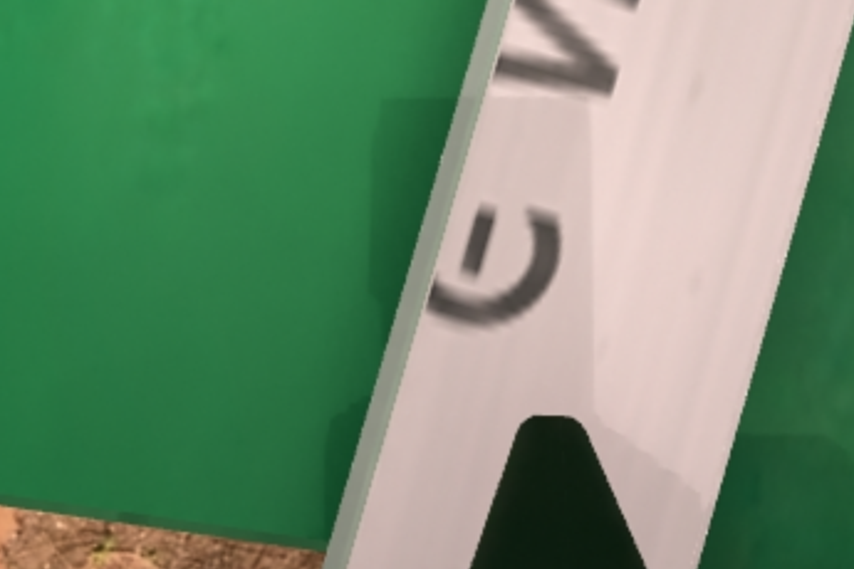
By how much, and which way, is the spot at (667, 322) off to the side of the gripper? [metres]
0.013 metres right.
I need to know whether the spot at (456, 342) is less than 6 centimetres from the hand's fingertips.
Yes.
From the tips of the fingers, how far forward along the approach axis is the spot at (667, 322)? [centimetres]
2.7 centimetres.
